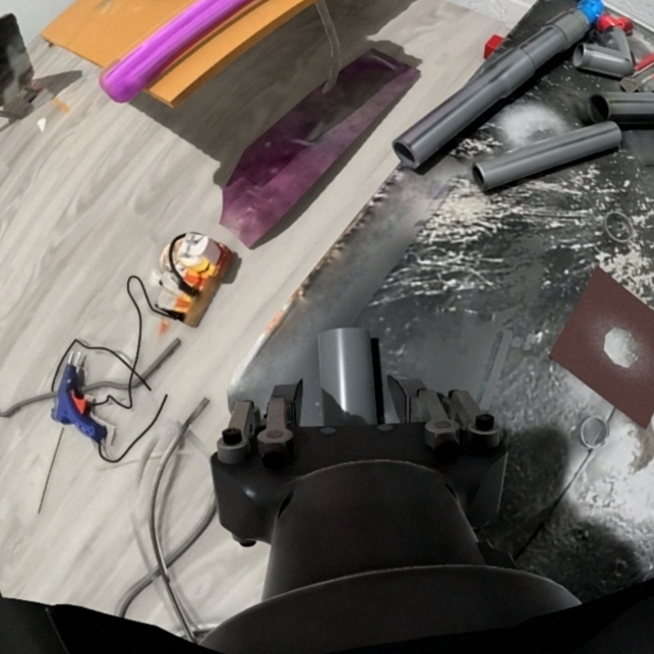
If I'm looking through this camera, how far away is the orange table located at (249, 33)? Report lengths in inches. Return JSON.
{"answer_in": 15.4}

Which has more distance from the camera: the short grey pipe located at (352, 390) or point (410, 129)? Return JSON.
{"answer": "point (410, 129)"}

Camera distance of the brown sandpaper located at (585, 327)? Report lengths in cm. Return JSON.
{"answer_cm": 24.6}

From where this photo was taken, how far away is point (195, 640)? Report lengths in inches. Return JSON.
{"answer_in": 17.6}

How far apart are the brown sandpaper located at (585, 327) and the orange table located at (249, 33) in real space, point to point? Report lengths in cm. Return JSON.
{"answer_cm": 45.9}

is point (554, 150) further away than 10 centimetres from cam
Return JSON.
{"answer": true}

